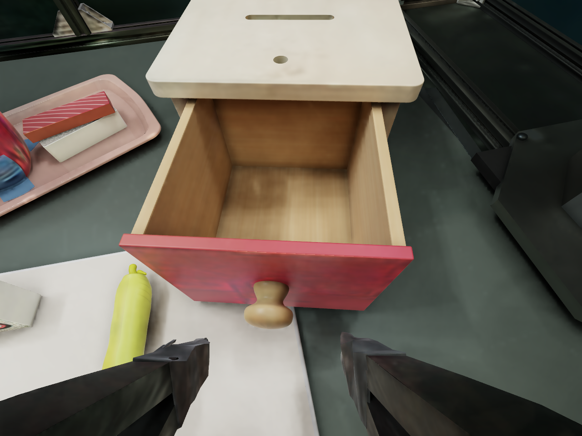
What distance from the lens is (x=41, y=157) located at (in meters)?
0.27

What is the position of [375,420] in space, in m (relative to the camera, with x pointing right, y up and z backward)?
(0.025, -0.059, -0.078)

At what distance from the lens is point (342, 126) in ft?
0.64

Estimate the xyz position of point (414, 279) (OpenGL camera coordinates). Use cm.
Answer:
(9.0, -4.5, -19.5)

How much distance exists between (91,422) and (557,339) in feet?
0.81

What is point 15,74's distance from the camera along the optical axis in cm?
35.2

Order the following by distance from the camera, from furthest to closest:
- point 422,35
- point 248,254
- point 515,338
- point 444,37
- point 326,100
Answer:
point 444,37
point 422,35
point 515,338
point 326,100
point 248,254

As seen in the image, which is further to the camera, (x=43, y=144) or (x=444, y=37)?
(x=444, y=37)

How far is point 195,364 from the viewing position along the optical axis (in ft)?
0.32

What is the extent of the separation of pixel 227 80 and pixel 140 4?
36.5 centimetres

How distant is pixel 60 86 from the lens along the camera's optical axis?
1.098 feet

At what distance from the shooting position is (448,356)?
0.554 feet

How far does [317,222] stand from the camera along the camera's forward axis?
0.20m

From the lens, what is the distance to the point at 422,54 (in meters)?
0.33

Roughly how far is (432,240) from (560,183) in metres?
0.10

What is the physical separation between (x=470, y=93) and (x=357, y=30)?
18.2 cm

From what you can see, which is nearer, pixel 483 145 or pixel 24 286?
pixel 24 286
